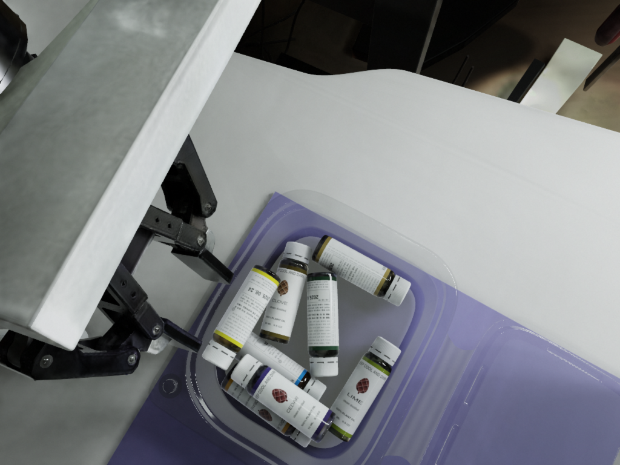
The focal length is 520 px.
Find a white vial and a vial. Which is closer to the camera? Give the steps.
White vial: at (364, 273), depth: about 39.8 cm
Vial: at (293, 399), depth: about 36.1 cm
Depths: 36.1 < 39.8
Closer to the camera: vial
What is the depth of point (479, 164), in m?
0.44
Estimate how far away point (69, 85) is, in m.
0.14
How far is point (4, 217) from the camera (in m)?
0.12
